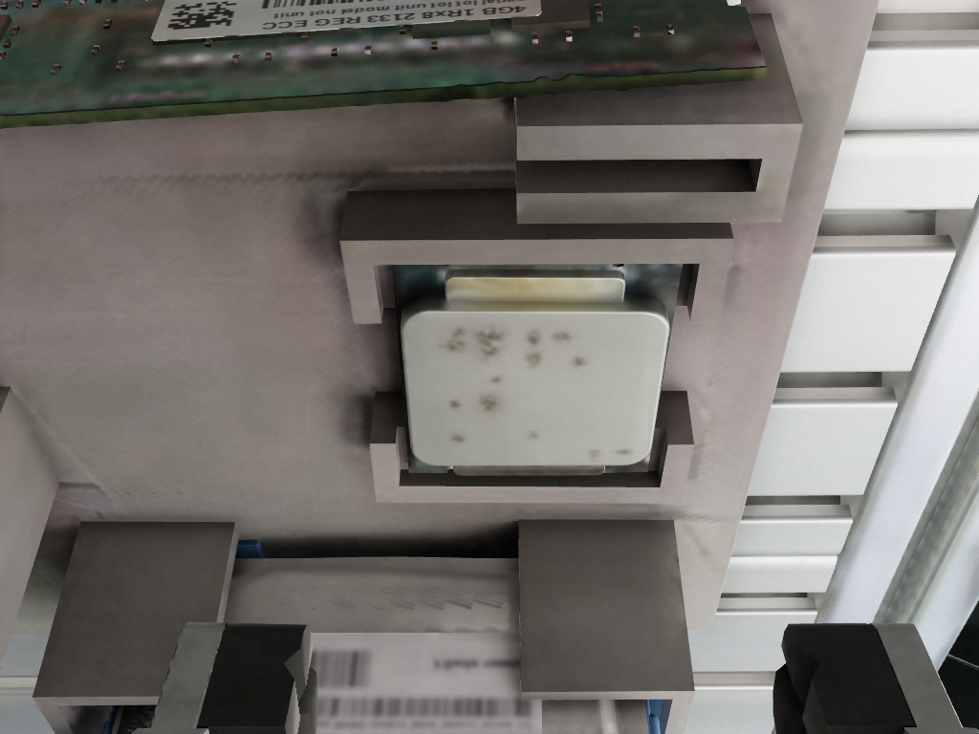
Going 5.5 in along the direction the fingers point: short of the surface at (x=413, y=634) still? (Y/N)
N
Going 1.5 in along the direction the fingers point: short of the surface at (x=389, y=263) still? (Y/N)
Y
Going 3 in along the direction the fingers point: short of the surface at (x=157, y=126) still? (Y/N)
N
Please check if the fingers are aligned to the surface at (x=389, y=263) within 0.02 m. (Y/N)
N
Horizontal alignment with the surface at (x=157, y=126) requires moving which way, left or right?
Confirmed: left.
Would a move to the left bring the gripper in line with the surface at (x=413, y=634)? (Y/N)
Y
